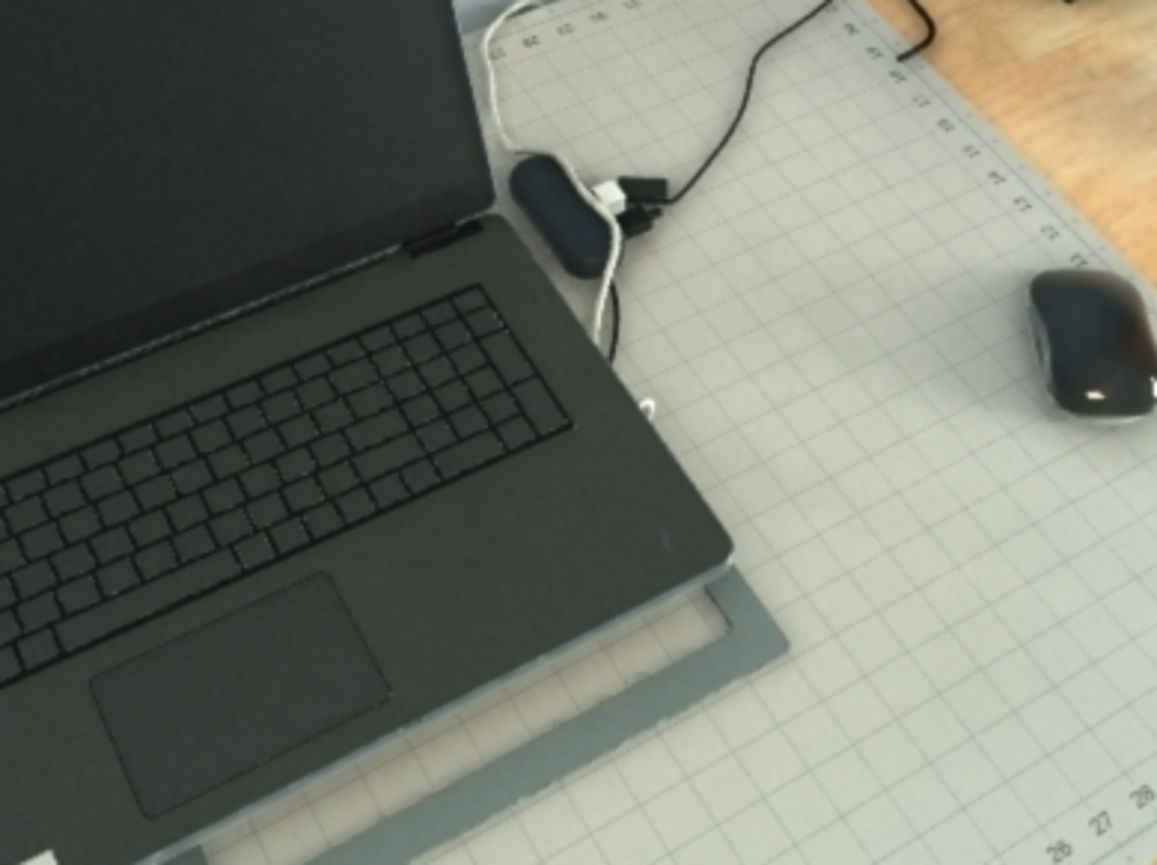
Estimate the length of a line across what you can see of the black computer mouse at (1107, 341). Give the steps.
Actual size ≈ 6.5 cm
Endpoints: (1035, 357), (1153, 331)
Apparent size = √((1153 − 1035)² + (357 − 331)²) = 121 px
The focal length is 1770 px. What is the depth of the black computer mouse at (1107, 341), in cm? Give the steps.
Distance = focal length × actual size / apparent size = 1770 × 6.5 / 121 = 95.1 cm
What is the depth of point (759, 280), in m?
1.016
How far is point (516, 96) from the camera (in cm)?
110.4
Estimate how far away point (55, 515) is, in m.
0.828
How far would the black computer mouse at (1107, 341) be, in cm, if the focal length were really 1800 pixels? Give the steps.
Distance = focal length × actual size / apparent size = 1800 × 6.5 / 121 = 96.7 cm
